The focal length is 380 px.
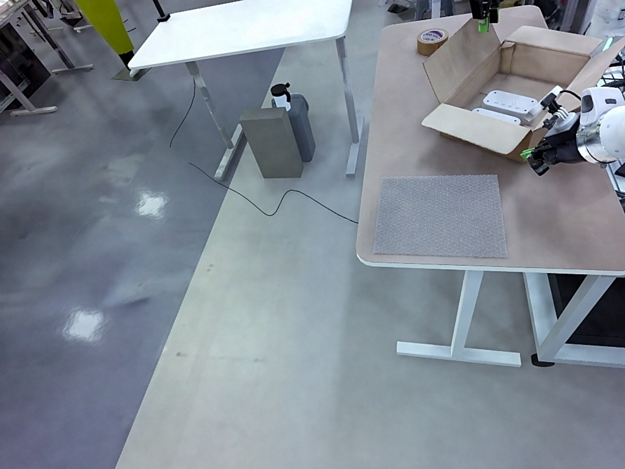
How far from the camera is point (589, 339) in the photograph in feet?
4.513

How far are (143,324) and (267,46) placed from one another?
1543 mm

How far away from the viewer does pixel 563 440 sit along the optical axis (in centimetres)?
136.4

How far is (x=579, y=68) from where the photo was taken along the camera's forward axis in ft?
3.583

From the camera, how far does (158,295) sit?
7.006 ft

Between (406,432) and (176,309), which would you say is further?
(176,309)

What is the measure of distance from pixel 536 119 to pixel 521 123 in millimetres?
57

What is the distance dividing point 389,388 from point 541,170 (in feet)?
3.690

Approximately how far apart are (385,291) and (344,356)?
373 millimetres

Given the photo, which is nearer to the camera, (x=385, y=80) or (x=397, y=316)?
(x=385, y=80)

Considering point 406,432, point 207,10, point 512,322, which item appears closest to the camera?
point 406,432

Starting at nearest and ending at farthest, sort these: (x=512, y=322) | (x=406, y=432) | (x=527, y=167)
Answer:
1. (x=527, y=167)
2. (x=406, y=432)
3. (x=512, y=322)

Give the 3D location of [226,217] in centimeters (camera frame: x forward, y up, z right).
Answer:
(239.9, 10.9, -53.6)

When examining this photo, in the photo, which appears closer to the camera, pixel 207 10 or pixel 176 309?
pixel 176 309

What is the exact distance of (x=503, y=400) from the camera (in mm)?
1478

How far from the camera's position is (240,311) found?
196.3 centimetres

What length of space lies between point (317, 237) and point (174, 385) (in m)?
1.027

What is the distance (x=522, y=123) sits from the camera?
1.078 m

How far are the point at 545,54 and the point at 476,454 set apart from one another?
1354 mm

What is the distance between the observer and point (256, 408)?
1.653m

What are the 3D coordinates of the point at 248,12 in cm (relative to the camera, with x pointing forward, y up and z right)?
(209.5, 121.0, -34.8)

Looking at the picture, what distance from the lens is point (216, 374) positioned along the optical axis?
1787 millimetres

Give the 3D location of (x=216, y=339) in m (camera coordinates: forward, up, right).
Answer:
(1.895, -0.519, -0.474)
